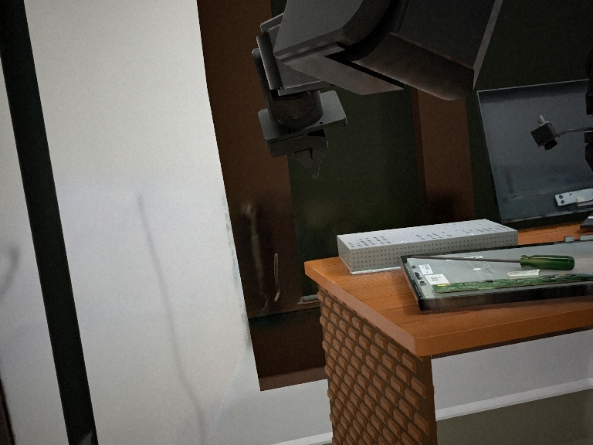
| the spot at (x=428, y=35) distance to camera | 43.8 cm. |
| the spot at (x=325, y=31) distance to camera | 47.8 cm. |
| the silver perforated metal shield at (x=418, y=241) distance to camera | 97.5 cm. |
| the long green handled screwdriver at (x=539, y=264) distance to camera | 81.1 cm. |
